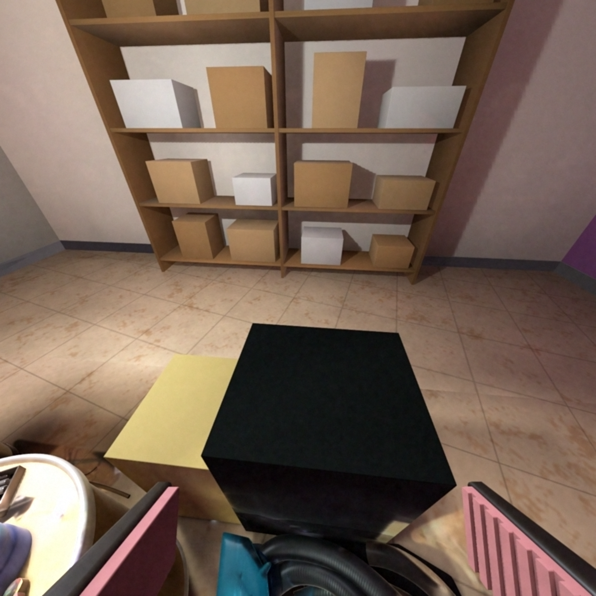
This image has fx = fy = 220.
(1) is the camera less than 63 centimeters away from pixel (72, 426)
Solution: no
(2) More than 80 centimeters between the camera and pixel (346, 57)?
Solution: yes
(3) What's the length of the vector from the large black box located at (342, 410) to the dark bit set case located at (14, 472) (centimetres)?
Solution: approx. 62.1 centimeters
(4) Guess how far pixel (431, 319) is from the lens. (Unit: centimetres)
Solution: approx. 166.3 centimeters
